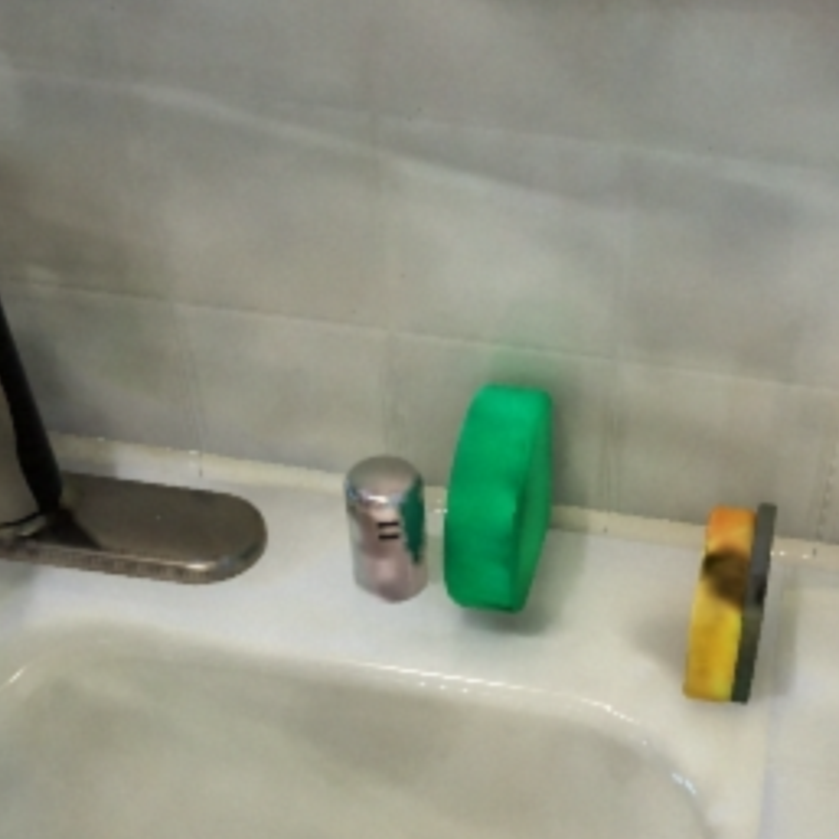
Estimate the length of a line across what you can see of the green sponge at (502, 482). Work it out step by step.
Physical size ≈ 10.9 cm
Edge pixels: (484, 609), (516, 385)
Apparent size = sqrt((516 - 484)^2 + (609 - 385)^2) = 226 px
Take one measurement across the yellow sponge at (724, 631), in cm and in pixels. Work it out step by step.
Physical size ≈ 9.4 cm
Edge pixels: (713, 701), (745, 509)
Apparent size = sqrt((745 - 713)^2 + (701 - 509)^2) = 195 px
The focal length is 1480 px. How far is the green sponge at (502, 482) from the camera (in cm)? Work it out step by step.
Distance = focal length * physical size / apparent size = 1480 * 10.9 / 226 = 71.4 cm
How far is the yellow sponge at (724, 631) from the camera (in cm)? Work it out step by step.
Distance = focal length * physical size / apparent size = 1480 * 9.4 / 195 = 71.3 cm
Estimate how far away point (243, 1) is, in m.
0.612
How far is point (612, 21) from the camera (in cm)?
59.5
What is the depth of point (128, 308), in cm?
73.5
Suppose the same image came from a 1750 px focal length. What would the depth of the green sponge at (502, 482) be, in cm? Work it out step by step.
Distance = focal length * physical size / apparent size = 1750 * 10.9 / 226 = 84.4 cm
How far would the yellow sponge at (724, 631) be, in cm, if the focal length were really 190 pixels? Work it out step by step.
Distance = focal length * physical size / apparent size = 190 * 9.4 / 195 = 9.2 cm
